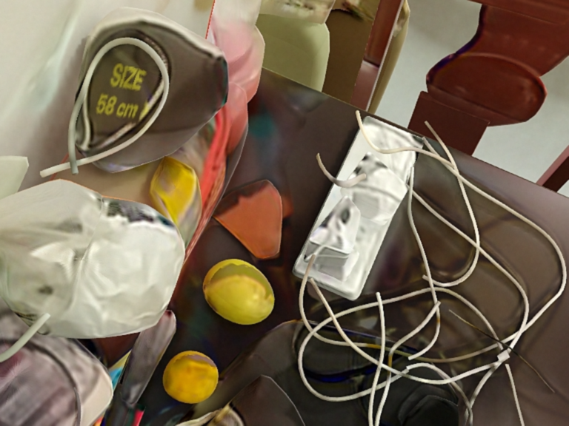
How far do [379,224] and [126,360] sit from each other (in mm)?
322

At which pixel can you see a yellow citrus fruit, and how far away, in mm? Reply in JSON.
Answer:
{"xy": [234, 296], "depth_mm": 688}

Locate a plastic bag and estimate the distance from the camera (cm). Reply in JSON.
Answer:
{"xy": [64, 245], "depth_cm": 55.0}

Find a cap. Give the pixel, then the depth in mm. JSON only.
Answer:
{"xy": [133, 115], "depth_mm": 659}

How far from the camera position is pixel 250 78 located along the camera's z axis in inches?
30.79

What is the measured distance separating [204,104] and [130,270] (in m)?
0.204

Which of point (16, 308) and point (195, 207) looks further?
point (195, 207)

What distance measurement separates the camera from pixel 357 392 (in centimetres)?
71.9

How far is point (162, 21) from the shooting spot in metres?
0.683

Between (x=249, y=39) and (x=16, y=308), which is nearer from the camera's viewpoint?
(x=16, y=308)

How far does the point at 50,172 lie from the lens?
2.091 feet

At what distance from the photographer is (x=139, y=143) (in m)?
0.662

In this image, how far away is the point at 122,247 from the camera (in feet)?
1.879

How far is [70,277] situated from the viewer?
555 millimetres

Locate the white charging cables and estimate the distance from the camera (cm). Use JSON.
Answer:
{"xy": [450, 167], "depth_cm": 81.5}

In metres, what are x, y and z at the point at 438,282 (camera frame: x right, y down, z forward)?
(0.180, 0.081, 0.766)

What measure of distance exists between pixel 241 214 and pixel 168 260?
0.592 ft

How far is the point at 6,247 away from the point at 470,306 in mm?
496

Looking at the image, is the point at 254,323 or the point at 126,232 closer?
the point at 126,232

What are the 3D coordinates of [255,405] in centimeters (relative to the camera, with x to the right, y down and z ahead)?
(-2.9, 19.8, 67.1)

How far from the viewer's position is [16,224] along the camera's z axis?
0.549m
